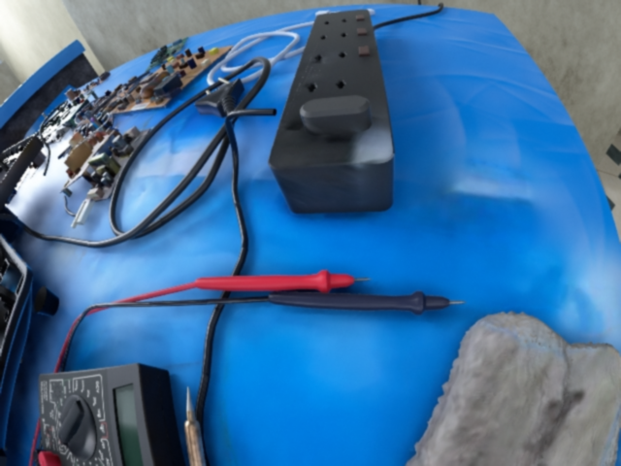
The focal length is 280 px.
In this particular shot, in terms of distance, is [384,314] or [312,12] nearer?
[384,314]

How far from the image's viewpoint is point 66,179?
29.8cm

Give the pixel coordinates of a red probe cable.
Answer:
(143,296)

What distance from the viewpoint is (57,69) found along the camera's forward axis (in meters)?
0.699

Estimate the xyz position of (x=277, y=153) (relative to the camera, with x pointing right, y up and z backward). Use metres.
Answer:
(-0.017, 0.040, -0.140)

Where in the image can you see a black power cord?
(227, 94)

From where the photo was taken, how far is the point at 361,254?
144mm

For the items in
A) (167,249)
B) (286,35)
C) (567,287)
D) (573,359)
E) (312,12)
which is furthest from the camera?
(312,12)

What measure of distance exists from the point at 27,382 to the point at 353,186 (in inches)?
12.96

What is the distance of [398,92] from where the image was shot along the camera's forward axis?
0.212m

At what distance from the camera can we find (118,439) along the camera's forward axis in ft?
0.296

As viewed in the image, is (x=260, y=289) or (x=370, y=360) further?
(x=260, y=289)

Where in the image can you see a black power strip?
[328, 85]

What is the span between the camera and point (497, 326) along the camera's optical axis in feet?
0.319

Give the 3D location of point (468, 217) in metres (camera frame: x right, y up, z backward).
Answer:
(0.088, 0.008, -0.141)

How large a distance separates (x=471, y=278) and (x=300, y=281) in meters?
0.085

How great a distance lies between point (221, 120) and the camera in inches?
9.67

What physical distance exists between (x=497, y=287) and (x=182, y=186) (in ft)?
0.645

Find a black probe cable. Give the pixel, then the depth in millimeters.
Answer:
(106,305), 137 millimeters

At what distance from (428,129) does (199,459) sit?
0.777 feet

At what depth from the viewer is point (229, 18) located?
644 millimetres
